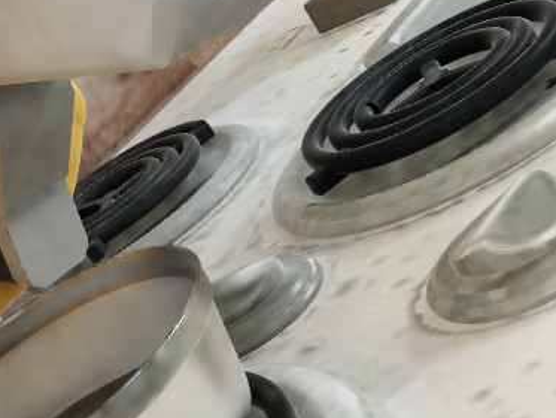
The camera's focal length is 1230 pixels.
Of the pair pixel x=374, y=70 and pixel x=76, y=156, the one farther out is pixel x=374, y=70.
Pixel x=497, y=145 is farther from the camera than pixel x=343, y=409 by eighty-one millimetres.
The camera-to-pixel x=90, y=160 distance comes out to six hundred twenty-four millimetres.
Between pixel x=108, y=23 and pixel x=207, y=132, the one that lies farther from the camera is pixel x=207, y=132.
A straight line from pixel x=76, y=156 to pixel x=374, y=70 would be one hundred ninety-four millimetres long.
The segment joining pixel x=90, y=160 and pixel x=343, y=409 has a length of three hundred eighty-one millimetres.
